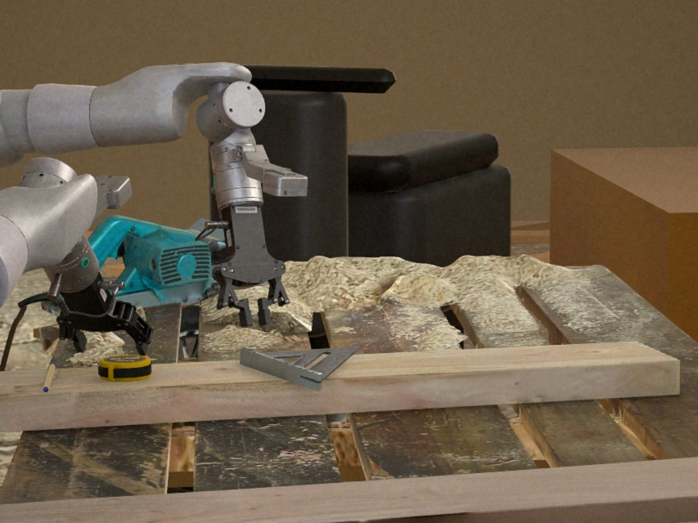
viewer distance to the spot at [73, 287] (feet):
6.9
further back: the spot at [498, 377] or the spot at [327, 520]:
spot at [498, 377]
sensor-to-pale wooden plank at [587, 364] distance (feet):
7.9
camera depth of the grey metal speed square at [303, 378] (feet):
7.5
additional distance the spot at [400, 346] beyond the spot at [173, 77] (feet):
1.2
